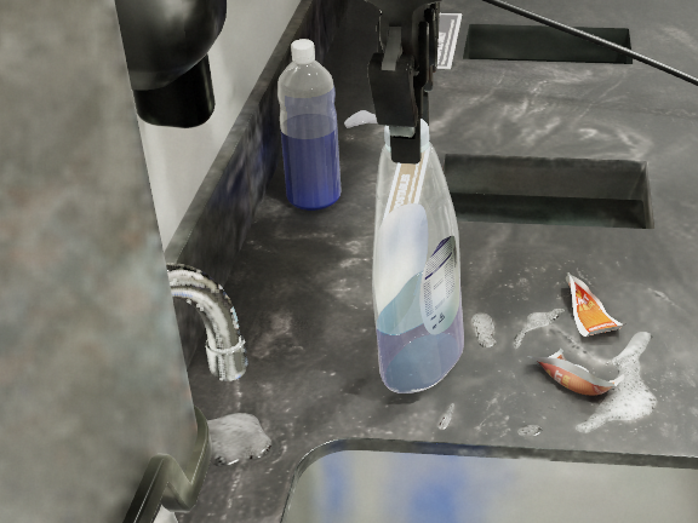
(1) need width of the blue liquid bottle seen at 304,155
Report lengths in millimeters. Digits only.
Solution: 58
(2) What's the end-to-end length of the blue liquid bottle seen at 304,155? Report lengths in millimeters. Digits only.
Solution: 159
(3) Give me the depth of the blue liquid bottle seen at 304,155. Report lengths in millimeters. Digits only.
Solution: 1130
